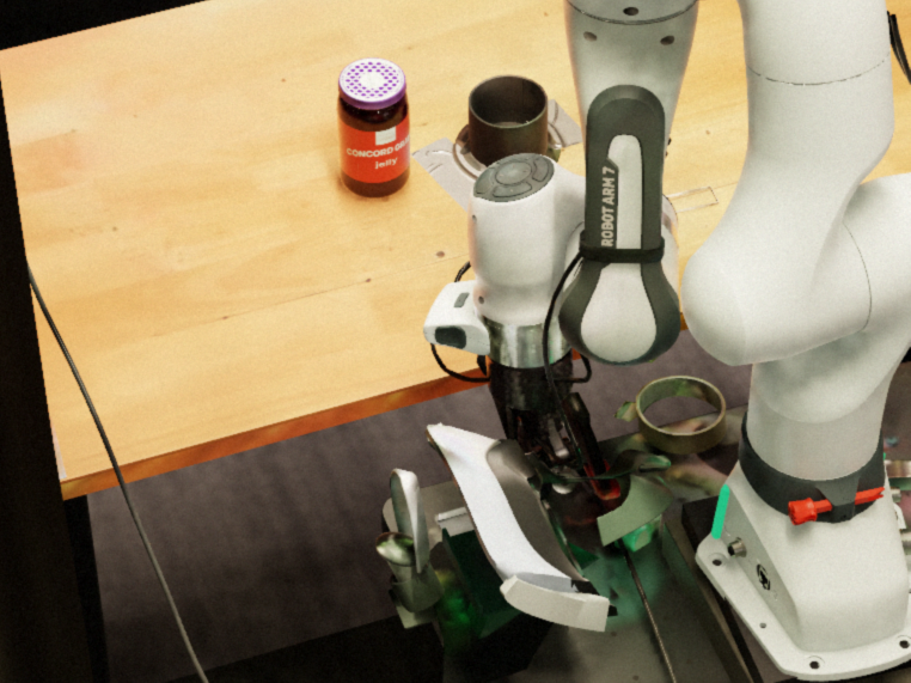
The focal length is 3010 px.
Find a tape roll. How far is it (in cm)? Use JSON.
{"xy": [678, 444], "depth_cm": 276.6}
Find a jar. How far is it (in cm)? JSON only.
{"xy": [362, 153], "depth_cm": 295.8}
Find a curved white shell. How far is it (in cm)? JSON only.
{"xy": [537, 569], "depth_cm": 248.6}
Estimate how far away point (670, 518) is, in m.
2.728
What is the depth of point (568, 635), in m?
2.639
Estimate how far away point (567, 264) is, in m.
2.531
